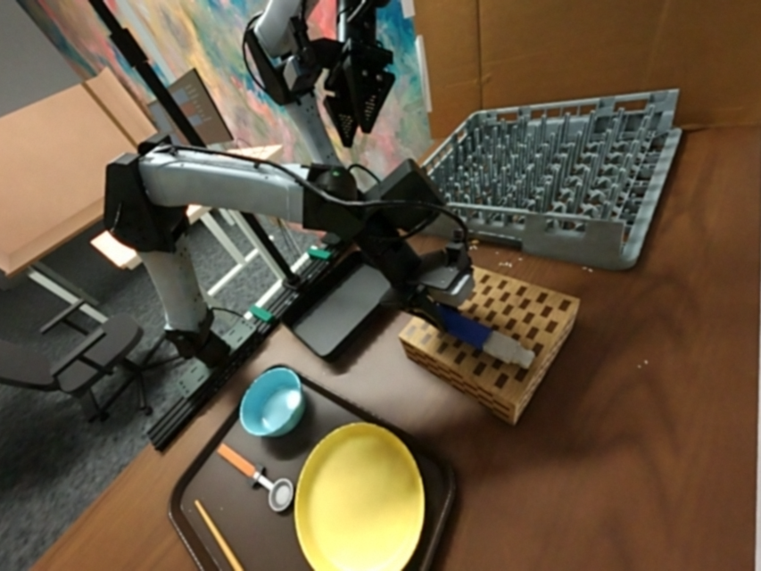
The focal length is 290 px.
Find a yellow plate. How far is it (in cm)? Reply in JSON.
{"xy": [350, 487], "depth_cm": 41.7}
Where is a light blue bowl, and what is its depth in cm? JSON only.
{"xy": [273, 414], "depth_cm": 54.1}
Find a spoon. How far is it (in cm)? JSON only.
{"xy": [277, 492], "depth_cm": 44.6}
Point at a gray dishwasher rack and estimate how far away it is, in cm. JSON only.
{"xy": [526, 133], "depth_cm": 86.9}
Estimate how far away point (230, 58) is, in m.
1.567
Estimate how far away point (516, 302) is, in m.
0.451
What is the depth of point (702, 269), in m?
0.461
